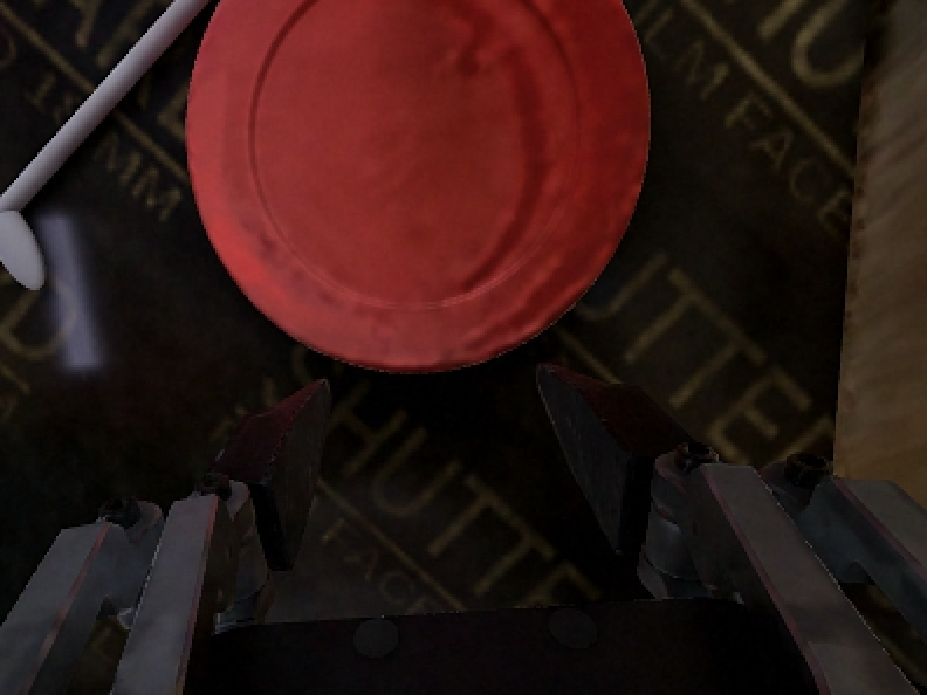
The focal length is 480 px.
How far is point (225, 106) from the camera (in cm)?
13.2
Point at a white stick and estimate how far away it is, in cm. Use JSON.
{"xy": [10, 237], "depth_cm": 15.6}
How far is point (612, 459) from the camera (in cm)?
8.4
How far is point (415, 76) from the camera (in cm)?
13.0
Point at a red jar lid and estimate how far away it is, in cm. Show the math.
Location: (417, 113)
Edge pixels: (187, 150), (648, 150)
Size in the image = 648 - 187 = 461 px
Physical size ~ 12.5 cm
Distance = focal length * physical size / size in the image = 480 * 12.5 / 461 = 13.0 cm
